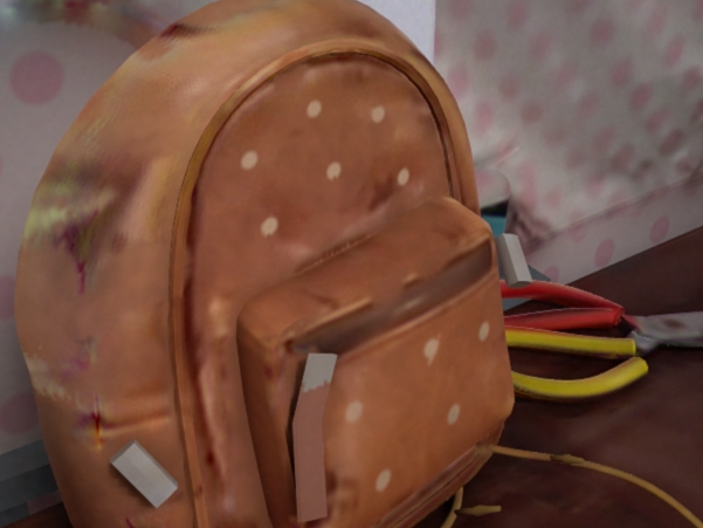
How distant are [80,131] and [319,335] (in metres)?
0.108

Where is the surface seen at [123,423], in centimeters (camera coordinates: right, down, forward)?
(-7.7, 5.4, 32.5)

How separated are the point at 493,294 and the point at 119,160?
16.2cm

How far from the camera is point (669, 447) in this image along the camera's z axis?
0.458 metres

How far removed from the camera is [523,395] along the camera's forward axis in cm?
48.2

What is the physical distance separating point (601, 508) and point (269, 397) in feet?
0.571

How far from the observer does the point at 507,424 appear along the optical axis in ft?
1.548

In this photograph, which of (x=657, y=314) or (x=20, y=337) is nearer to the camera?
(x=20, y=337)

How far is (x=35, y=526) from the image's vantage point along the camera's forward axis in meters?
0.407

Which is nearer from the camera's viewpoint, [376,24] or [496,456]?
[376,24]

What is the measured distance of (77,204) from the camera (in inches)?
12.43

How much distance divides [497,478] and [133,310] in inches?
7.86

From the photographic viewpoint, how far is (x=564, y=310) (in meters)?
0.540

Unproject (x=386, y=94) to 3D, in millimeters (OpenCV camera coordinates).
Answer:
(13, -65, 371)

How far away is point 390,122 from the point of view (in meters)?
0.374

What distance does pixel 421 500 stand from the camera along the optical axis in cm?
40.3

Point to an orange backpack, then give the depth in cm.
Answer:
(270,219), 33.8 cm

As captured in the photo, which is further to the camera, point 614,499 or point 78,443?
point 614,499
